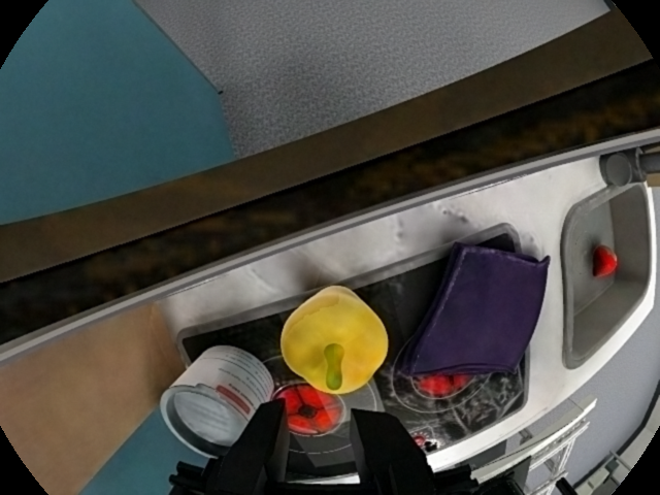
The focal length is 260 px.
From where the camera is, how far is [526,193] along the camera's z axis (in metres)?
0.156

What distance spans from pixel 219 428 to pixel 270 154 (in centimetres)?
17.5

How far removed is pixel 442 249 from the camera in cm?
15.8

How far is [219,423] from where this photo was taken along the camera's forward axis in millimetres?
124

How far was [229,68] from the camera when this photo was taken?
0.741 metres

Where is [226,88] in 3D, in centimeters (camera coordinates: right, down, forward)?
(-37.0, -56.8, 74.9)

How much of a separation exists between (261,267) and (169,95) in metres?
0.499

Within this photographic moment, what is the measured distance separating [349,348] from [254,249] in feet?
0.298

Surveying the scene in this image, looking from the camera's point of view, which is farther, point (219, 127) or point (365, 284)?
point (219, 127)

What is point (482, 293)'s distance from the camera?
0.149 metres

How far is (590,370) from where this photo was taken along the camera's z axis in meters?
0.171

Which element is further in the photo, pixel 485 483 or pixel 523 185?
pixel 485 483

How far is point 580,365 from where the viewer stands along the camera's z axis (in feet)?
0.540

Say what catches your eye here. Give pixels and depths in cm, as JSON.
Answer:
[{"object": "yellow bell pepper", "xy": [350, 344], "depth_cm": 10.8}, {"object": "purple cloth", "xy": [471, 339], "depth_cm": 15.3}, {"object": "red strawberry", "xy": [604, 262], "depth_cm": 19.1}]

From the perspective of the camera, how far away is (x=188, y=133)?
465 millimetres

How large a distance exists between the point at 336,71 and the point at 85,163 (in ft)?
2.652

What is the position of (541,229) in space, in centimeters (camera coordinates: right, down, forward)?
(17.0, -1.5, 15.9)

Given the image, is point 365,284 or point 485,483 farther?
point 485,483
